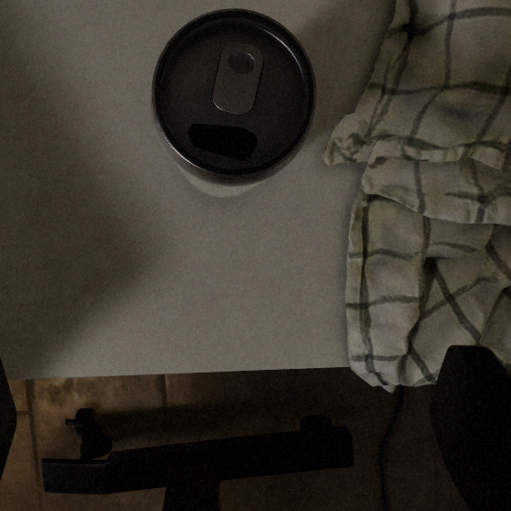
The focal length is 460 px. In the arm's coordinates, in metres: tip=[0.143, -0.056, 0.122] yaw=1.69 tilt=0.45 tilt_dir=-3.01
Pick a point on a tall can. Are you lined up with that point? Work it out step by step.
Tall can: at (229, 68)
Going straight down, the gripper lands at: (217, 256)
Error right in the picture ≈ 0.003 m
Error up in the picture ≈ 0.075 m
Picture right, in the arm's axes = (cos(yaw), sin(yaw)) = (cos(1.69), sin(1.69)) = (-0.119, 0.993)
Picture up, in the arm's axes = (-sin(yaw), cos(yaw)) = (-0.993, -0.119)
Move = error right × picture right + error up × picture up = 0.003 × (-0.119, 0.993) + 0.075 × (-0.993, -0.119) = (-0.075, -0.006) m
Target = tip + move = (0.143, -0.056) + (-0.075, -0.006) = (0.068, -0.062) m
Length of the move = √((-0.075)² + (-0.006)²) = 0.075 m
Lined up (within 0.02 m)? 0.075 ≥ 0.02, so no
